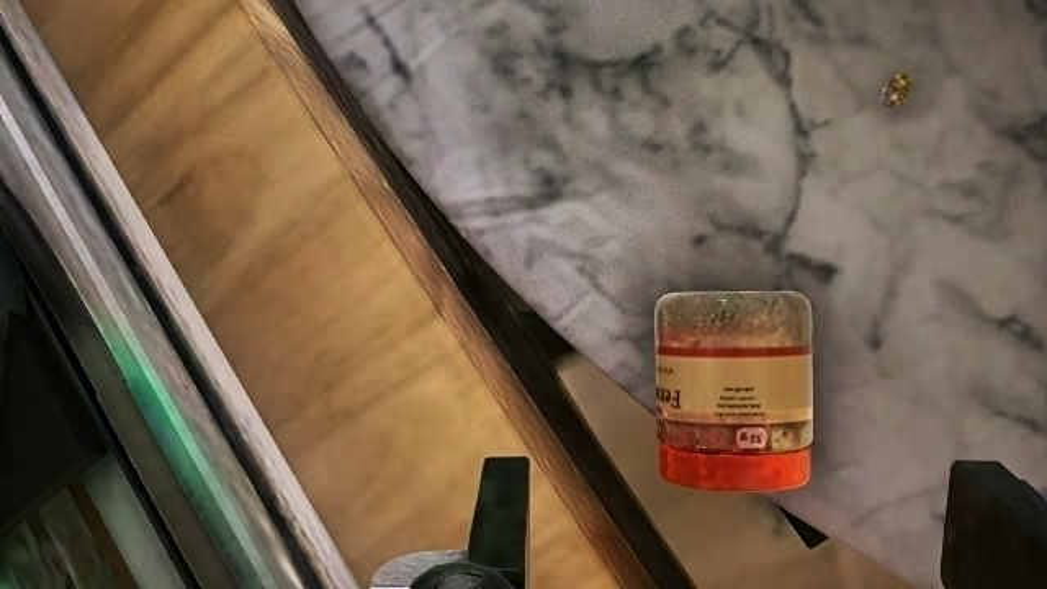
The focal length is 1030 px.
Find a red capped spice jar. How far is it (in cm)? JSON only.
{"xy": [753, 388], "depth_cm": 27.9}
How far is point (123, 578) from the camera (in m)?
0.339
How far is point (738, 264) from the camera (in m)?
0.323
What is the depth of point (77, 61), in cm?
34.9
